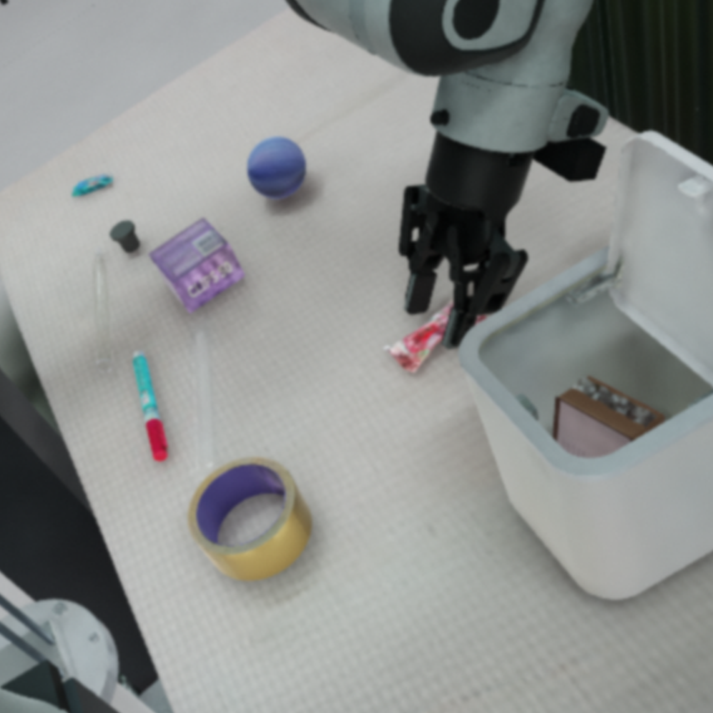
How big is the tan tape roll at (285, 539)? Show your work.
True size ≈ 10.0 cm
Opposite edges: (214, 472), (289, 565)
Size in the image = √((289 - 214)² + (565 - 472)²) = 119 px
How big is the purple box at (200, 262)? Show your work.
True size ≈ 8.2 cm
Opposite edges: (166, 285), (229, 243)
Size in the image = √((229 - 166)² + (285 - 243)²) = 76 px
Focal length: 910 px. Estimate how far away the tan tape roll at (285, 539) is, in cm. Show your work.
Depth = focal length · true size / size in the image = 910 · 10.0 / 119 = 76.5 cm
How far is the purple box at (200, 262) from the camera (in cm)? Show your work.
Depth = focal length · true size / size in the image = 910 · 8.2 / 76 = 98.2 cm
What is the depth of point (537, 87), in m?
0.62
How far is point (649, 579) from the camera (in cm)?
58.8
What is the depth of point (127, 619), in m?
1.31
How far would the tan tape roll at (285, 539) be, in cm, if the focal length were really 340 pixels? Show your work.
Depth = focal length · true size / size in the image = 340 · 10.0 / 119 = 28.6 cm
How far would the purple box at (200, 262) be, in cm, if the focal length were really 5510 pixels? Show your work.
Depth = focal length · true size / size in the image = 5510 · 8.2 / 76 = 594.5 cm
